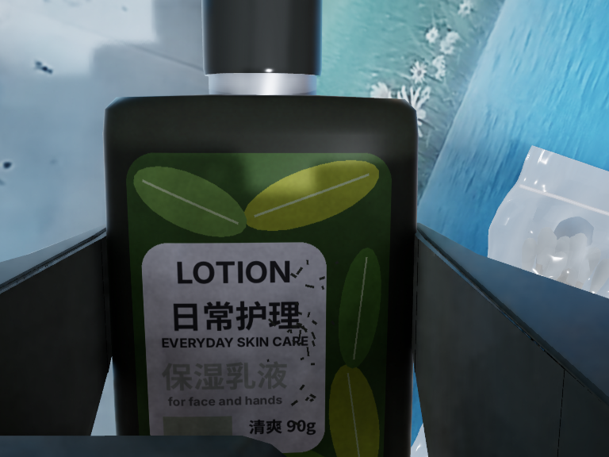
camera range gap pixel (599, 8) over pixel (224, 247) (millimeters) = 81
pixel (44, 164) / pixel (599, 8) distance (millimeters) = 174
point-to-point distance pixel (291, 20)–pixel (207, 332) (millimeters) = 54
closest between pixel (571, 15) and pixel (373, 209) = pixel (373, 209)
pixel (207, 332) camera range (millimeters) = 107
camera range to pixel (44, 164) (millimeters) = 187
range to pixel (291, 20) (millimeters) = 100
